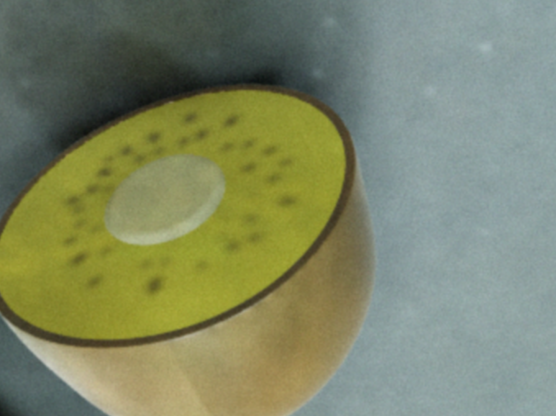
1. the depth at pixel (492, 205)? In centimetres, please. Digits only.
16.5
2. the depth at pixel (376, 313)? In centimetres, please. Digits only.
17.6
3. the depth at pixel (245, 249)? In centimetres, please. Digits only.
12.6
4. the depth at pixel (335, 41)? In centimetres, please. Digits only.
14.9
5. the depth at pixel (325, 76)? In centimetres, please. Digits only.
15.2
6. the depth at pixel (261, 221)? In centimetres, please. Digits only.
12.9
